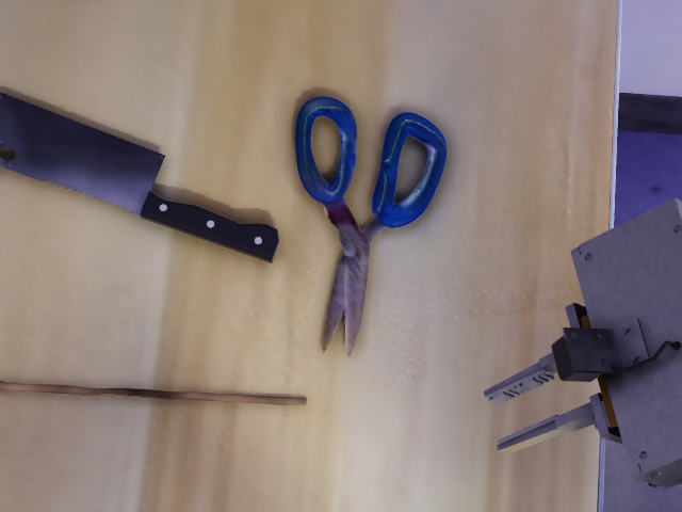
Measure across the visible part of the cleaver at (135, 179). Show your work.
Actual size ≈ 4.6 cm
Opposite edges: (126, 205), (147, 148)
Size in pixels = √((147 − 126)² + (205 − 148)²) = 61 px
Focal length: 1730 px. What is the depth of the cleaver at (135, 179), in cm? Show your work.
Distance = focal length × actual size / size in pixels = 1730 × 4.6 / 61 = 130.5 cm
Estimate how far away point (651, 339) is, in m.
0.98
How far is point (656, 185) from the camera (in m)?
2.02
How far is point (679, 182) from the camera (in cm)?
202.1
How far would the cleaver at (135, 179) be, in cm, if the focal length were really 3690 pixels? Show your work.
Distance = focal length × actual size / size in pixels = 3690 × 4.6 / 61 = 278.3 cm
